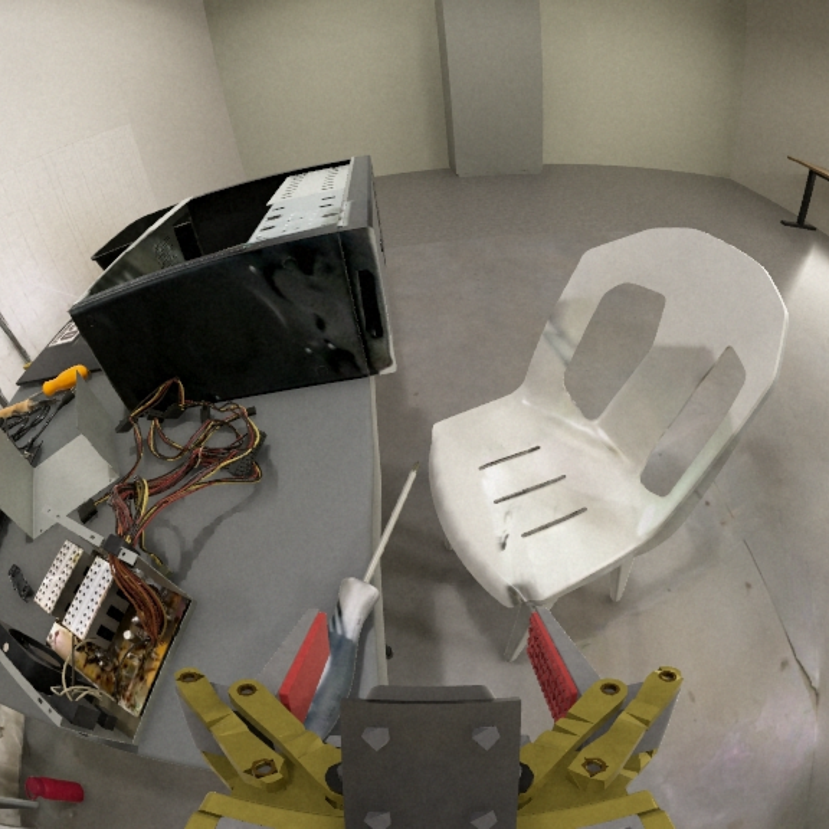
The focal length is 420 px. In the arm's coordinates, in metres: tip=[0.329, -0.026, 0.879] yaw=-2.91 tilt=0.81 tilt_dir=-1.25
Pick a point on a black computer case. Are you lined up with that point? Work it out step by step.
Black computer case: pixel (314, 241)
Where the gripper would land if lowered straight down: (459, 719)
Gap right in the image ≈ -0.097 m
Gap up in the image ≈ 0.297 m
Image right, in the arm's axes = (cos(yaw), sin(yaw)) = (cos(-2.91), sin(-2.91)) = (-0.973, -0.230)
Image up, in the arm's axes = (-sin(yaw), cos(yaw)) = (0.230, -0.973)
Move = gap right * image right + gap up * image up = -0.097 * (-0.973, -0.230) + 0.297 * (0.230, -0.973) = (0.163, -0.267) m
Target = tip + move = (0.329, -0.026) + (0.163, -0.267) = (0.492, -0.293) m
Length of the move = sqrt(0.163^2 + (-0.267)^2) = 0.313 m
Lined up (within 0.02 m)? 0.313 >= 0.02, so no
